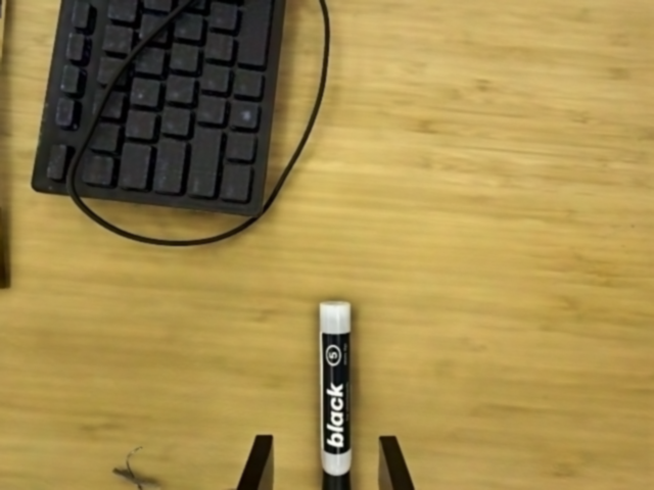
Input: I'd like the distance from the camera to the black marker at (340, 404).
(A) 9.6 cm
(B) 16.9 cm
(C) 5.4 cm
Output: B
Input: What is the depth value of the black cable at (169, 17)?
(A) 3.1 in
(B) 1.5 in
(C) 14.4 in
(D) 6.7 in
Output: D
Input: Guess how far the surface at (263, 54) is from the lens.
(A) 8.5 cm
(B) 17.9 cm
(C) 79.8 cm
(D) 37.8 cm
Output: B
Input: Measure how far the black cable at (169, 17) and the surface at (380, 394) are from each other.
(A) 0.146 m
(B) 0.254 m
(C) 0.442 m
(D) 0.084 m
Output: B
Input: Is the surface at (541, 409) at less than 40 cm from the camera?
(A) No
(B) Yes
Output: B
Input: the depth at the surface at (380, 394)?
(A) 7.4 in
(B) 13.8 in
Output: A
